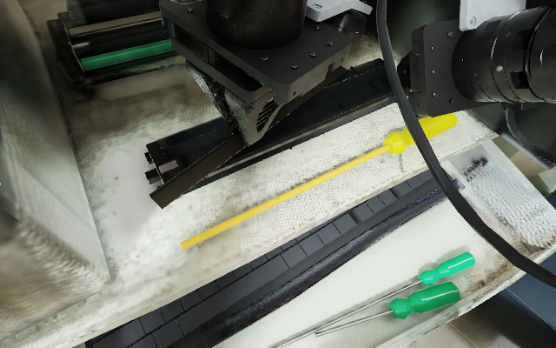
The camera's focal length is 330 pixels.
In this image, the depth of the green screwdriver at (440, 291) is roughly 35.2 centimetres.
The dark brown strip at (212, 157) lies at a distance from the yellow screwdriver at (394, 145) of about 16.8 centimetres.
From the lens, the point at (434, 26) is about 23.0 centimetres away.
Along the camera's viewing axis, the dark brown strip at (212, 157) is 25.9 centimetres out.
Measured from the camera, the yellow screwdriver at (394, 145) is 30.9 centimetres away.
In camera coordinates, the point at (253, 93) has a depth of 18.6 centimetres.
